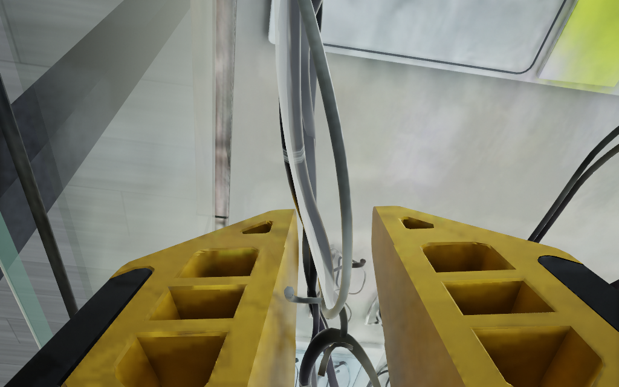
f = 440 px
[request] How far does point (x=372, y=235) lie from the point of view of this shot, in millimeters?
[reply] ~98 mm
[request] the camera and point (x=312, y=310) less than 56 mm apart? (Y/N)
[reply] N
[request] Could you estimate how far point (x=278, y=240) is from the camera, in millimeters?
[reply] ~77 mm
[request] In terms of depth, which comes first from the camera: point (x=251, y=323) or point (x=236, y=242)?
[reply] point (x=251, y=323)
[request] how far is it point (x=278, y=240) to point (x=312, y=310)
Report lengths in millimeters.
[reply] ~41 mm
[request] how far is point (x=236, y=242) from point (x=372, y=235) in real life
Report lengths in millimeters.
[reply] ~34 mm
